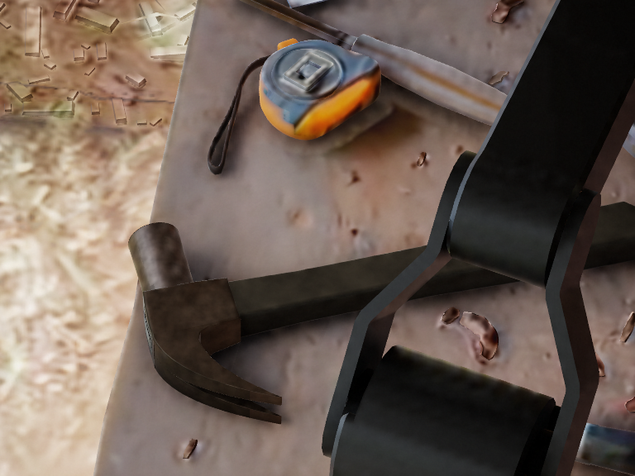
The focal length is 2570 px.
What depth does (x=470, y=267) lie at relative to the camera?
4.653ft

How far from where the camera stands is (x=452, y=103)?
4.959ft

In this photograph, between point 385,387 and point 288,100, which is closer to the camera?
point 385,387

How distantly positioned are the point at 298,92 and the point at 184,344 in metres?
0.191

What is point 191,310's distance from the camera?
139.0 cm

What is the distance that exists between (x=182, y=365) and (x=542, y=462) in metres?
0.509

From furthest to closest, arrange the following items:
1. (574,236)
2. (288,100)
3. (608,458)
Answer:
(288,100) > (608,458) > (574,236)

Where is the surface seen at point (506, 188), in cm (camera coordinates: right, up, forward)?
(6.4, 1.7, 87.3)

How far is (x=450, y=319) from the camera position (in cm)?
141.9

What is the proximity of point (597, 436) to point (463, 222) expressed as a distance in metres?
0.496

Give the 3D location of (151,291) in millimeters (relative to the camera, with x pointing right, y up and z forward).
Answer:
(-90, -29, 1397)

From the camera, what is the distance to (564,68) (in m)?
0.908

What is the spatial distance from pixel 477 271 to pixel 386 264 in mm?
50

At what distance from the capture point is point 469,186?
87.5cm

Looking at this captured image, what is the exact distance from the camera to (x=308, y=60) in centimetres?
150.1

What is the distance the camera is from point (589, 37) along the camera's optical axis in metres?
0.917

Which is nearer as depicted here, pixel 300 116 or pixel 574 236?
pixel 574 236
